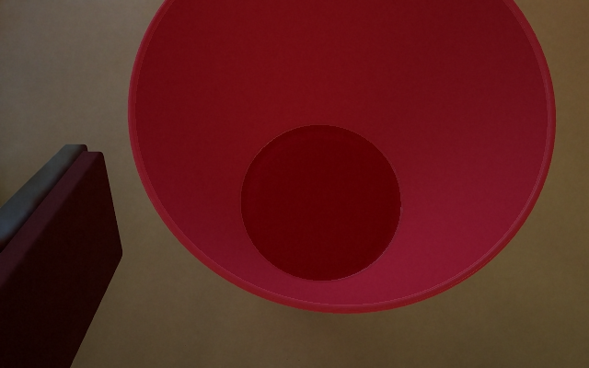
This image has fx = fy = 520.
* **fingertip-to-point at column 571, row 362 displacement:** Right: 7.3 cm / down: 7.8 cm / forward: 3.5 cm.
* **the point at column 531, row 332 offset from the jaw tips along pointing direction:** 4.1 cm.
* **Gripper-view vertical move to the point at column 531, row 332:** Down.
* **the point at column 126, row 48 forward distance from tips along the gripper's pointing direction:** 11.0 cm.
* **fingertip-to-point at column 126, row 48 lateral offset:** Left: 7.1 cm.
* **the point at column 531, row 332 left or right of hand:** Right.
